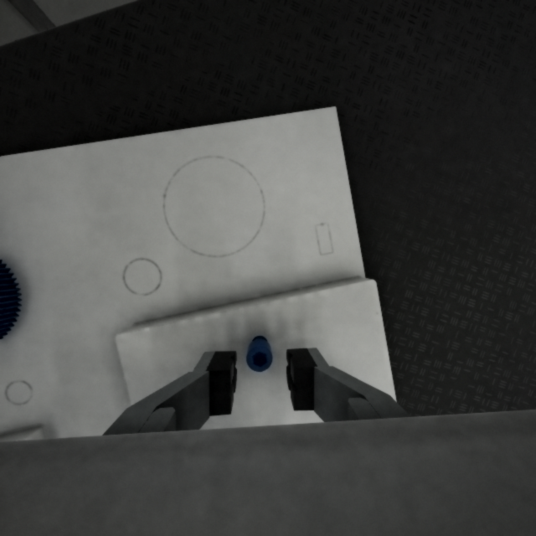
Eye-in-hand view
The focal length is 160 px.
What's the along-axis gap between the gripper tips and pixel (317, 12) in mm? 30 mm
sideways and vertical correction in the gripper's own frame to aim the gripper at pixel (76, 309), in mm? Left by 112 mm / up by 22 mm
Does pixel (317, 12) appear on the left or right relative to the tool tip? Right
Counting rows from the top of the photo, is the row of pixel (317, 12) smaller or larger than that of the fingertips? Smaller
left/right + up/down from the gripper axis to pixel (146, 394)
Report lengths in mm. Left by 63 mm / down by 22 mm
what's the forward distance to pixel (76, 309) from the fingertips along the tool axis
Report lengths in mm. 23 mm
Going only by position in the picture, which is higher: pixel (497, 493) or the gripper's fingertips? The gripper's fingertips
